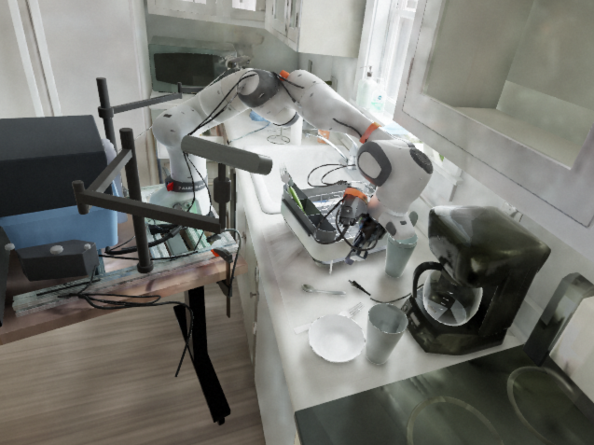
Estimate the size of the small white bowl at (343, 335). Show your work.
Actual span ≈ 13.7 cm
Edge pixels: (307, 338), (365, 338)
Span in pixels = 365 − 307 = 58 px
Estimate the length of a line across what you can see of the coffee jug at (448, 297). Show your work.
Actual span ≈ 17.5 cm
Edge pixels: (412, 275), (474, 313)
Span in pixels = √((474 − 412)² + (313 − 275)²) = 73 px
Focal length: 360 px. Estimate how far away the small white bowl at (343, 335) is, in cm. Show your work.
Depth = focal length × actual span / span in pixels = 360 × 13.7 / 58 = 85.0 cm
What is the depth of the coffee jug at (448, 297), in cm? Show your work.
Depth = focal length × actual span / span in pixels = 360 × 17.5 / 73 = 86.3 cm
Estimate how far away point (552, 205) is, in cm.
55.2
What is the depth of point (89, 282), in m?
0.97
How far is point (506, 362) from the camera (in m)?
0.90
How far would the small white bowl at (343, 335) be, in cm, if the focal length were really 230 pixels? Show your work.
Depth = focal length × actual span / span in pixels = 230 × 13.7 / 58 = 54.3 cm
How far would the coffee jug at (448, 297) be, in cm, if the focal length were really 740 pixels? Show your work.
Depth = focal length × actual span / span in pixels = 740 × 17.5 / 73 = 177.4 cm
